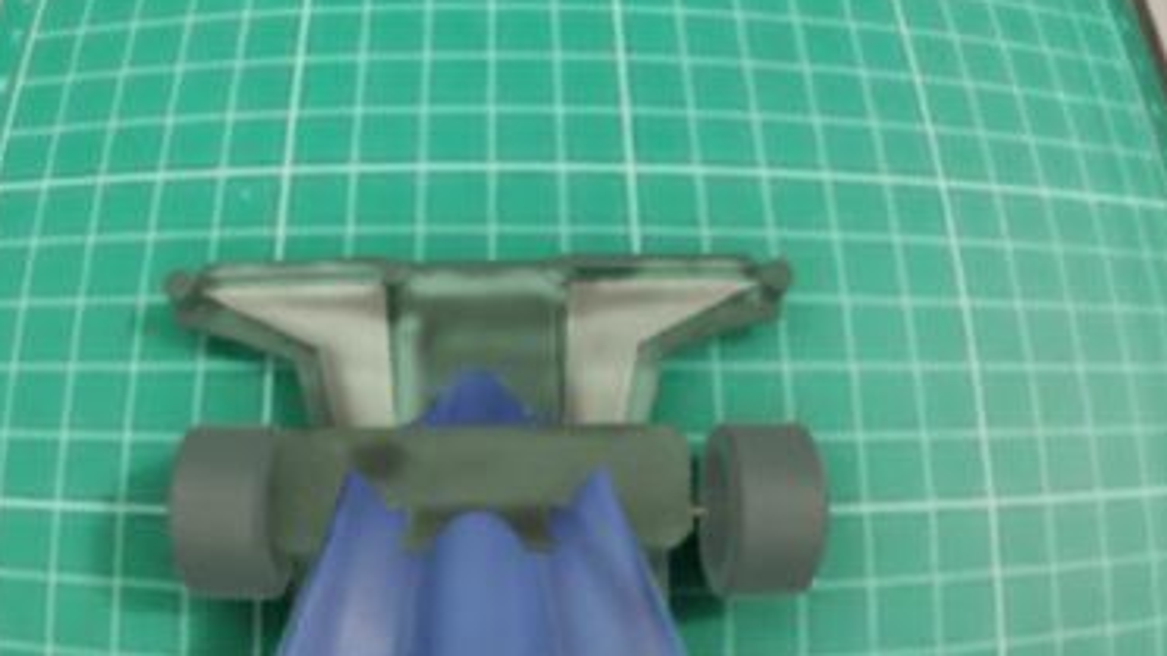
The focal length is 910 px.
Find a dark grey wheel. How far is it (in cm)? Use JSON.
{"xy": [751, 494], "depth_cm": 9.5}
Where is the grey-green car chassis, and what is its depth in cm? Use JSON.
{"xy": [362, 397], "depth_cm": 11.5}
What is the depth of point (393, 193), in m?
0.13
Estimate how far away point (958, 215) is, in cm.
12.8
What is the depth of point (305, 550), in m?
0.10
